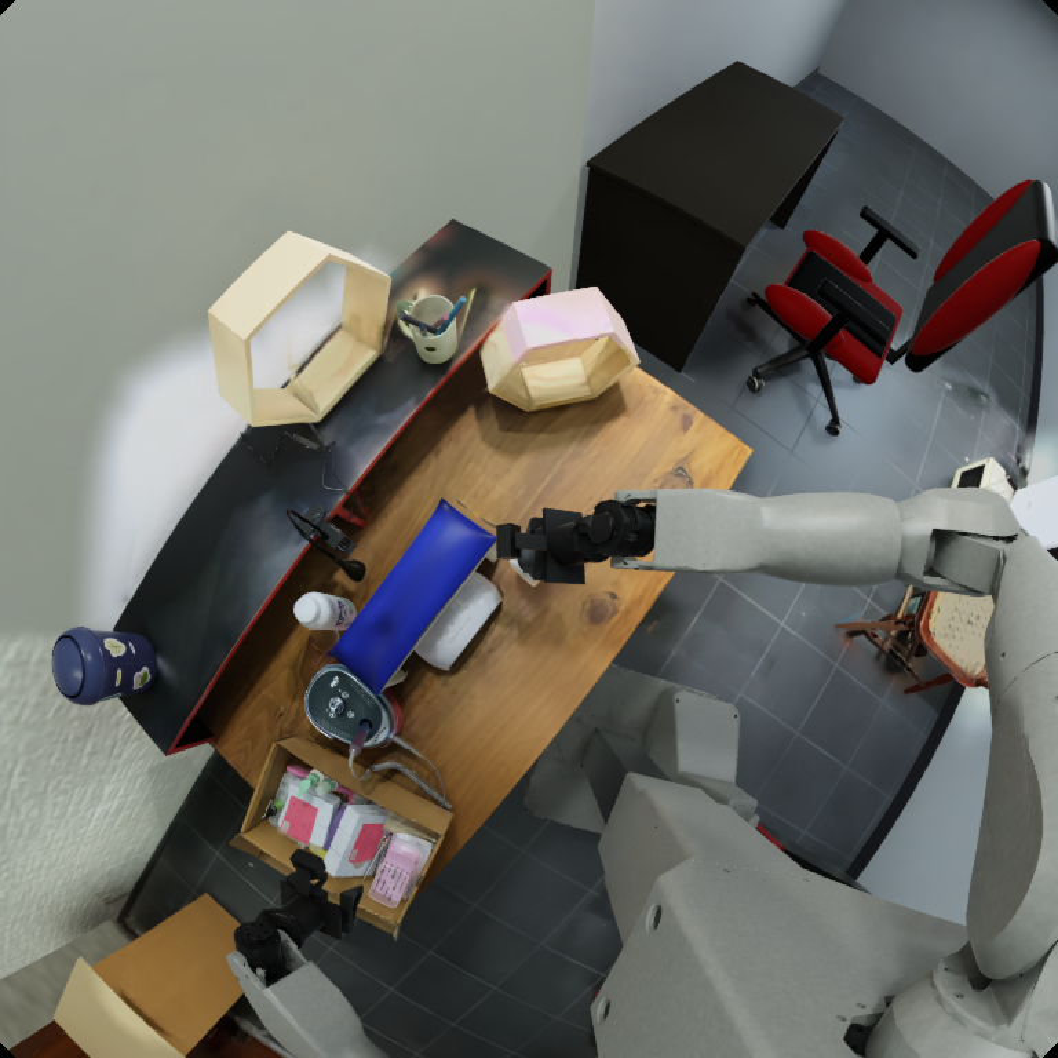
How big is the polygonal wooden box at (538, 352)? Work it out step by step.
Physical size ≈ 26.0 cm
Endpoints: (482, 364), (629, 335)
Apparent size = √((629 - 482)² + (364 - 335)²) = 150 px
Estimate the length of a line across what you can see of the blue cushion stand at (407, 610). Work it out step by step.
Physical size ≈ 30.5 cm
Endpoints: (358, 678), (473, 522)
Apparent size = √((473 - 358)² + (678 - 522)²) = 194 px
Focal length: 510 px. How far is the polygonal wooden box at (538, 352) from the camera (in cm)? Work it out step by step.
Distance = focal length · physical size / apparent size = 510 · 26.0 / 150 = 88.4 cm
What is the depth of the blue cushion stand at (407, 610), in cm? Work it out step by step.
Distance = focal length · physical size / apparent size = 510 · 30.5 / 194 = 80.2 cm
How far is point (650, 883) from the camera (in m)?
0.51
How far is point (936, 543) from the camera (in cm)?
43.8
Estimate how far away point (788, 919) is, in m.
0.30
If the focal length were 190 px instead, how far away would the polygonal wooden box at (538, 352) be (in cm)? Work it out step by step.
Distance = focal length · physical size / apparent size = 190 · 26.0 / 150 = 32.9 cm
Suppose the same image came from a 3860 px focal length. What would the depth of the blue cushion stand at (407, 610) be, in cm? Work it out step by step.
Distance = focal length · physical size / apparent size = 3860 · 30.5 / 194 = 606.9 cm
